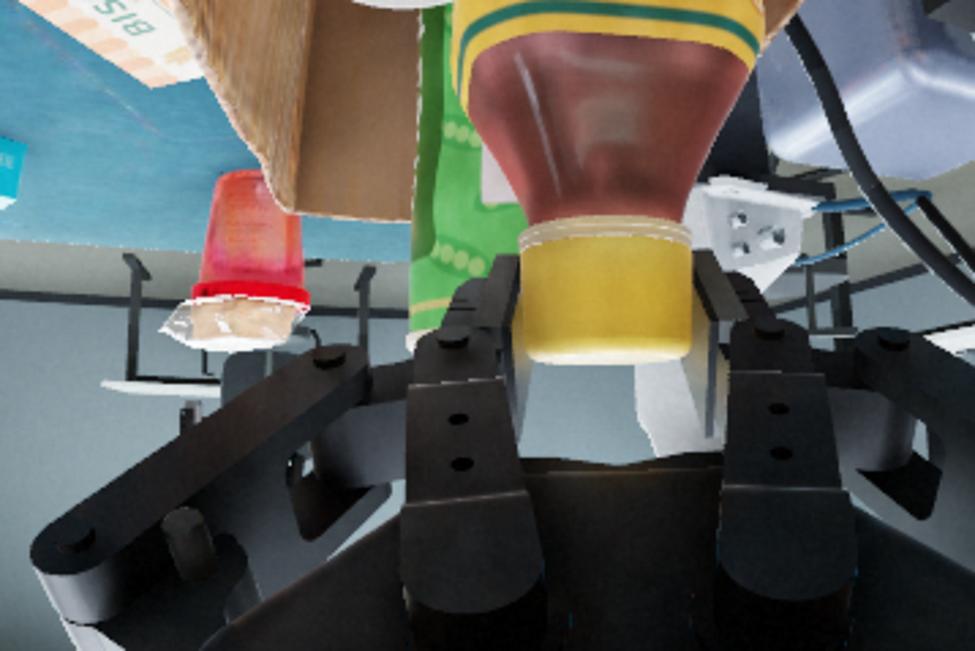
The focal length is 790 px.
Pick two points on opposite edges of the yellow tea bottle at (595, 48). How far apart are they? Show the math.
Real size ≈ 5.4 cm
Endpoints: (452, 39), (756, 59)
Size in the image = √((756 - 452)² + (59 - 39)²) = 305 px
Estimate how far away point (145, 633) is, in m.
0.068
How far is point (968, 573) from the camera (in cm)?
6.7
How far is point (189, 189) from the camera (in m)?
0.726
